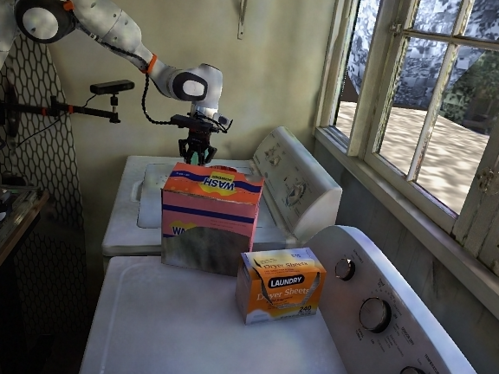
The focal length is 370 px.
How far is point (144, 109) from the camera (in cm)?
123.3
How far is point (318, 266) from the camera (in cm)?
86.0
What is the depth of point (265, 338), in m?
0.807
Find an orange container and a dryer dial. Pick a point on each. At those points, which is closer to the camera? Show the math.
Orange container: at (297, 293), depth ~ 84.1 cm
Dryer dial: at (377, 319), depth ~ 73.5 cm
Comparison: 73.5 < 84.1
Answer: dryer dial
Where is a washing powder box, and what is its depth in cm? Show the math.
Location: (210, 210)
Opposite edges: (197, 269), (214, 169)
Size in the image = sqrt((214 - 197)**2 + (269 - 169)**2) = 101 px
Actual size ~ 26.6 cm
Distance from the camera = focal length * actual size / size in the image = 370 * 26.6 / 101 = 97.4 cm
